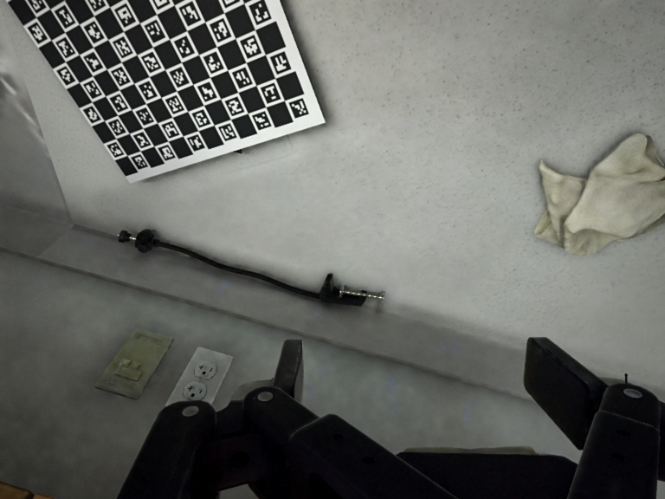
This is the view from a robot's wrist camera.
**Is the black flexible strip near (343,297) more remote from the camera than the cream cloth near (637,181)?**
yep

**From where the camera stands, is the surface at (253,442) or the surface at (190,249) closer? Tell me briefly.**
The surface at (253,442), I think.

**Would the surface at (119,84) be more than 24 cm from the camera in this shot?**
yep

**Between the black flexible strip near (343,297) and the cream cloth near (637,181), how far is it? [cm] Tell me briefly.**
They're about 48.5 cm apart.

**does the surface at (355,274) sit further than 100 cm away from the lens**
nope

